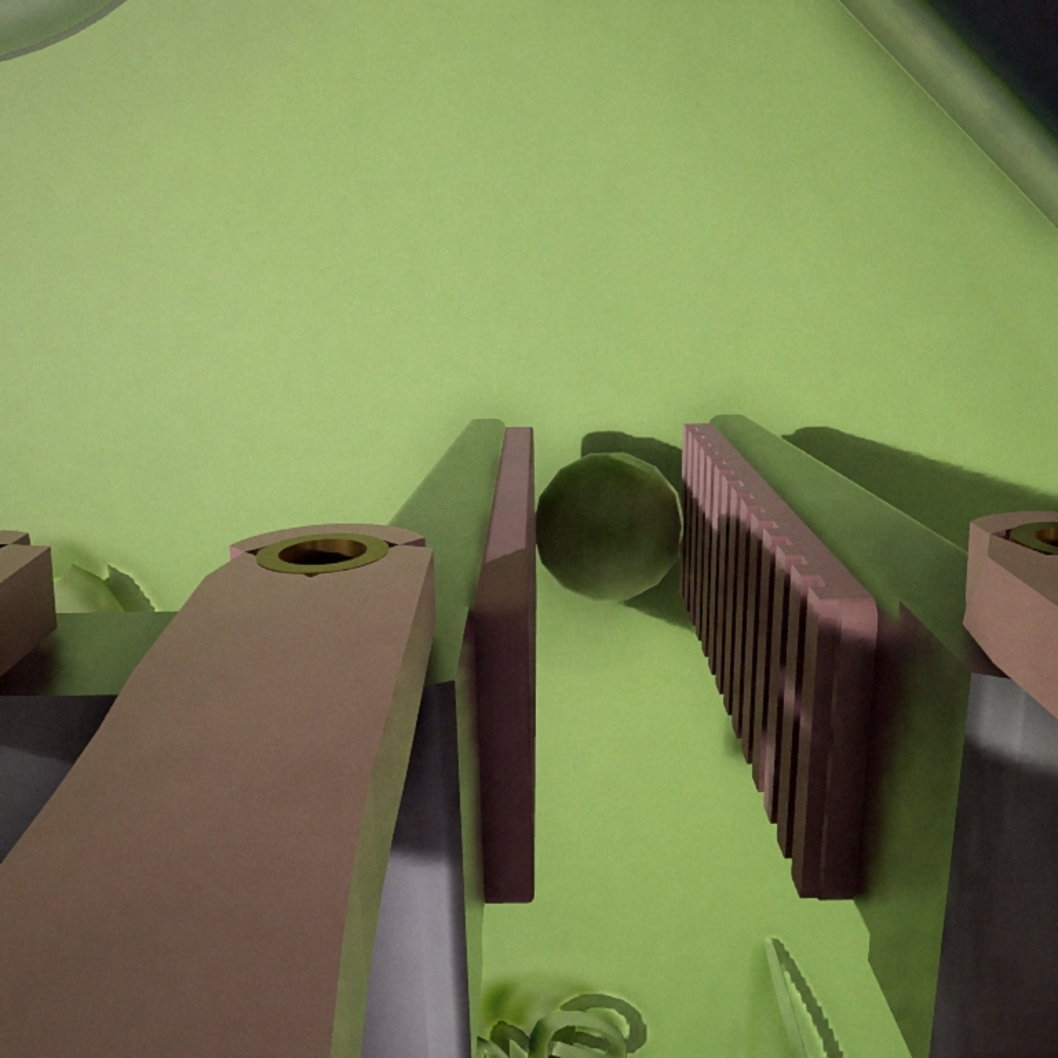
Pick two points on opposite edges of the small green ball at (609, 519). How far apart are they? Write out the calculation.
Actual size ~ 1.6 cm
Edges: (609, 453), (609, 600)
Size in pixels = 600 - 453 = 147 px
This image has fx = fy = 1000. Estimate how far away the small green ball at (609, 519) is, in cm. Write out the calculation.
Depth = focal length * actual size / size in pixels = 1000 * 1.6 / 147 = 10.9 cm
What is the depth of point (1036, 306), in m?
0.126
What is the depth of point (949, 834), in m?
0.045
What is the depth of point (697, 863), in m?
0.136
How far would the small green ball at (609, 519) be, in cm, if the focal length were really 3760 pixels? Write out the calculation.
Depth = focal length * actual size / size in pixels = 3760 * 1.6 / 147 = 40.9 cm
